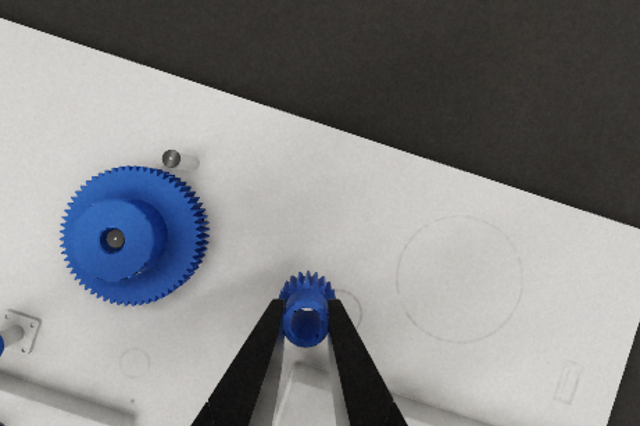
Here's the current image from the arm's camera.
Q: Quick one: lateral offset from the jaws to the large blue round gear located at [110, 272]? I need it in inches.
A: 3.1 inches to the left
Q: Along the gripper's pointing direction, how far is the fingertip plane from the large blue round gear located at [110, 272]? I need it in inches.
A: 0.6 inches
